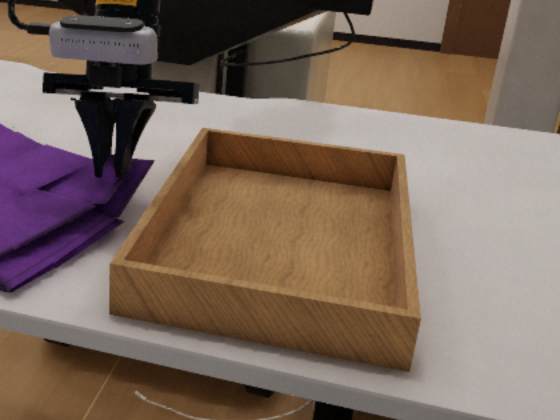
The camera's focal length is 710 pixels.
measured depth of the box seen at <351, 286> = 57.4 centimeters.
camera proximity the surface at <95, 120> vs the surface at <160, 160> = The surface at <95, 120>.
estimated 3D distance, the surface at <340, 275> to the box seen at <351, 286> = 1.6 centimeters.
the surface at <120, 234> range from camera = 61.4 centimeters.
